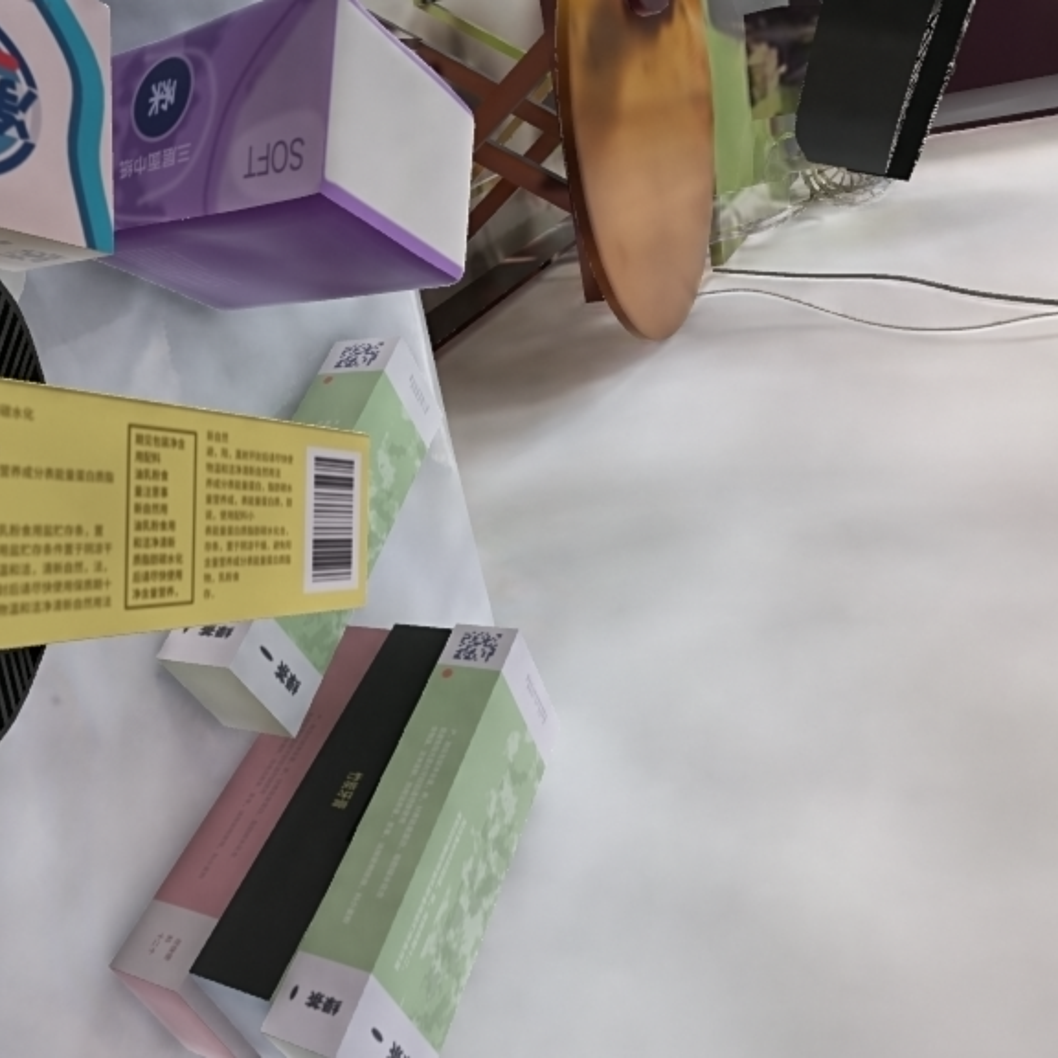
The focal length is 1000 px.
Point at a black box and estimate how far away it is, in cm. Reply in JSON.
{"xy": [241, 972], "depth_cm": 36.0}
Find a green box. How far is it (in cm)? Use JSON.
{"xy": [381, 961], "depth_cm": 34.9}
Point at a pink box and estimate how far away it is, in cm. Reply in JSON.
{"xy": [157, 952], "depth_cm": 38.0}
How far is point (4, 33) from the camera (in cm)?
21.8
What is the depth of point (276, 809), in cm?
41.6
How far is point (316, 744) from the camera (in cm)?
43.7
